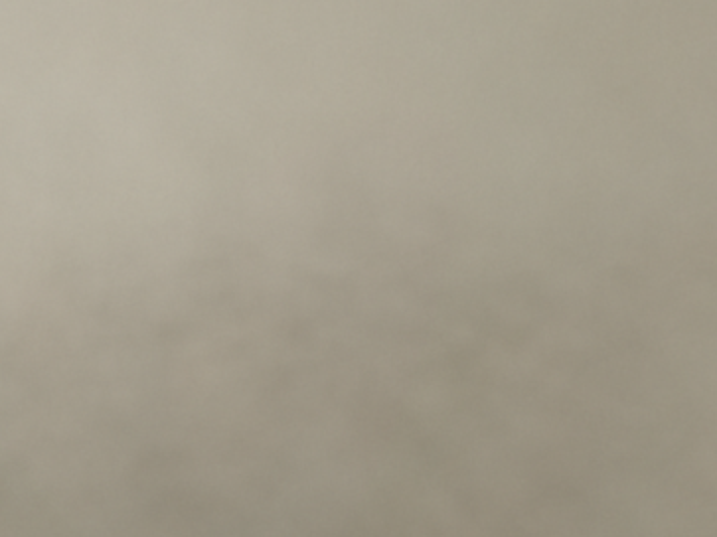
**Question:** Say the depth of the spot at [607, 500]. (Unit: cm) Format: JSON
**Answer:** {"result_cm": 24.9}

**Question:** Guess how far the spot at [210, 239] is from the lens. (Unit: cm) Format: JSON
**Answer:** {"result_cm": 27.2}

**Question:** Quick one: depth of the spot at [411, 42] in cm? Format: JSON
**Answer:** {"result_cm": 27.3}

**Question:** How much distance separates the camera from the spot at [392, 97] in cm? Format: JSON
**Answer:** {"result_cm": 27.2}

**Question:** What is the Euclidean distance between the spot at [392, 97] and the spot at [18, 77] in cm? Format: JSON
**Answer:** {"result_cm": 8.9}

**Question:** what depth is the spot at [445, 344] at
(Unit: cm) Format: JSON
**Answer:** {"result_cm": 26.0}

**Question:** How far away does the spot at [18, 77] sit from the point where this was shot in cm? Format: JSON
**Answer:** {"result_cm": 28.5}

